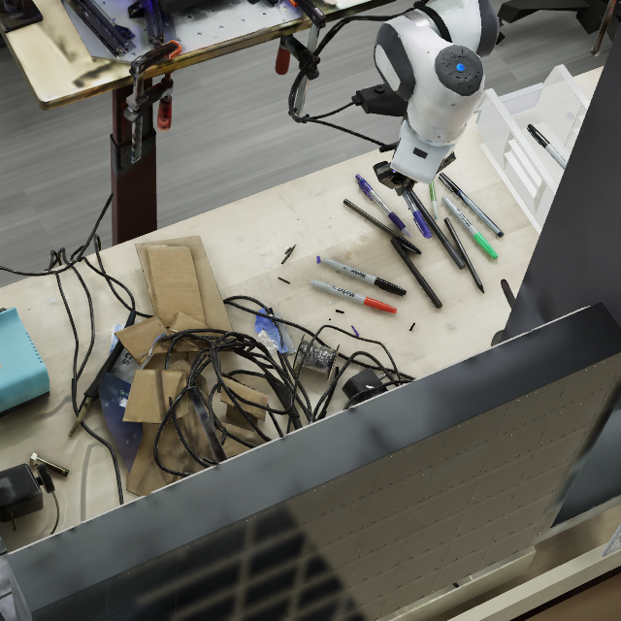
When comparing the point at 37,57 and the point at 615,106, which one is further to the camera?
the point at 37,57

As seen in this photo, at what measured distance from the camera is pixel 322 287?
2357 millimetres

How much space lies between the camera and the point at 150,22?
259.8 cm

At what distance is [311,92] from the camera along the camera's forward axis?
377.7 centimetres

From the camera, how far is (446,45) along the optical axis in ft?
6.955

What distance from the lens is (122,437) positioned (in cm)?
218.5

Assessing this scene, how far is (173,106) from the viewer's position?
3714mm

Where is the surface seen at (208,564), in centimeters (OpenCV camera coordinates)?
(-9.0, 22.2, 137.8)

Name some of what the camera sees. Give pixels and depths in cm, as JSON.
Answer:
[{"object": "dark blue packet", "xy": [132, 434], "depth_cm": 218.8}, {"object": "cardboard sheet", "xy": [178, 281], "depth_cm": 230.6}]

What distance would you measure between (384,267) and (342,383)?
8.58 inches

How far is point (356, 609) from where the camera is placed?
5.634 ft

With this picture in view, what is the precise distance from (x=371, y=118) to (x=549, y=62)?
0.499 m

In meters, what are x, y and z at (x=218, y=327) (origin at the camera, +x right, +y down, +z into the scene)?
(-0.133, 0.025, 2.284)

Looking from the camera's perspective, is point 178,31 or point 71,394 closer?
point 71,394

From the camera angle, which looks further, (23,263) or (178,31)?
(23,263)

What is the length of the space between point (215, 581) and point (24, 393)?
815 mm

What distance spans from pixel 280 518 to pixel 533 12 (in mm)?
2693

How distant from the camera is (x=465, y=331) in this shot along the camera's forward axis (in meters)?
2.351
